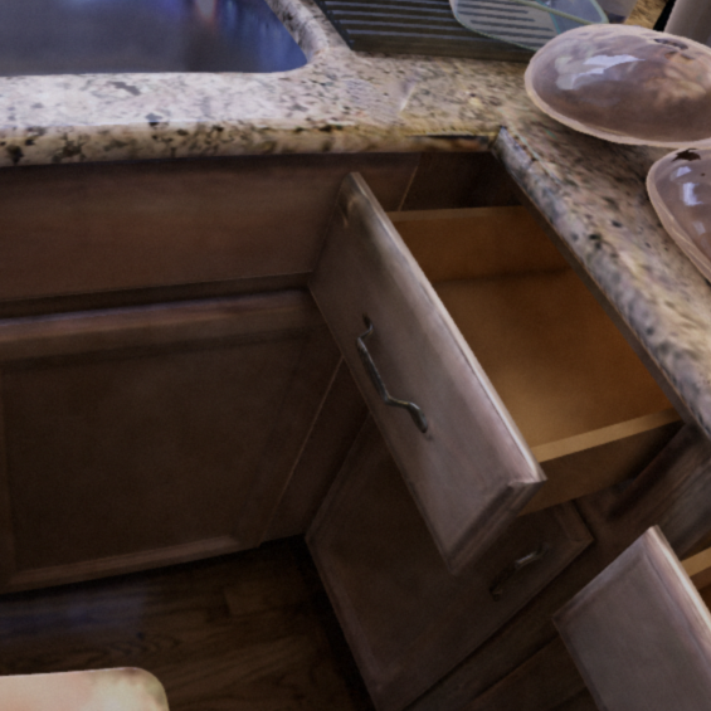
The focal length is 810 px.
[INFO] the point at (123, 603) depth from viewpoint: 1.248 m.
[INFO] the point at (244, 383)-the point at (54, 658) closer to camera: The point at (244, 383).
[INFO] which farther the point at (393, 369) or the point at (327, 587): The point at (327, 587).
